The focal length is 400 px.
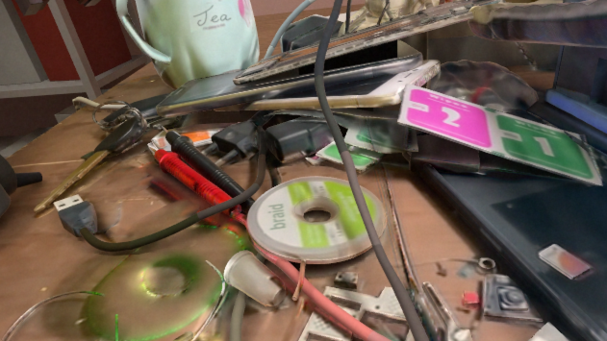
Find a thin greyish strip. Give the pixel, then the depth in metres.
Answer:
(439, 305), 0.119 metres

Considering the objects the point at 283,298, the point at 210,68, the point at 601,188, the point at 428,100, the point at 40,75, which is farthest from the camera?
the point at 40,75

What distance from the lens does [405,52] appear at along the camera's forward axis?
244mm

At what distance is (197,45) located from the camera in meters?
0.31

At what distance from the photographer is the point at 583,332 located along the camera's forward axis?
0.11 meters

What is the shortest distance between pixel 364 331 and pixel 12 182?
0.658 feet

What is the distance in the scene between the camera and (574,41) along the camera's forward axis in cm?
14.6

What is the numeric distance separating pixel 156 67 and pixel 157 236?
21.7 centimetres

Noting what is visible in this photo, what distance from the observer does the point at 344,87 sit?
0.721 ft

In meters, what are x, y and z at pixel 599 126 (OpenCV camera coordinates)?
(0.142, -0.021, 0.194)

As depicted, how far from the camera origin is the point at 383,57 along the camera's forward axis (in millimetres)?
236

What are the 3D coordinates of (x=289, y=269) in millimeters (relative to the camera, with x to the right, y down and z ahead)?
(-5, 33, 136)

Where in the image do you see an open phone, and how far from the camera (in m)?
(461, 12), 0.207 m

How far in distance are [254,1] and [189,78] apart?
118.6 centimetres

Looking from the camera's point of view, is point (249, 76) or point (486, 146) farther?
point (249, 76)

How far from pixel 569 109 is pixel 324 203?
0.478ft

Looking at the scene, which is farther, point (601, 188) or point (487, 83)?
point (487, 83)

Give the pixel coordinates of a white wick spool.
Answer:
(270, 228)

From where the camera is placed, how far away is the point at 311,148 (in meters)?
0.21

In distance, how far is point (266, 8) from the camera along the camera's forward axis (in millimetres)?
1397
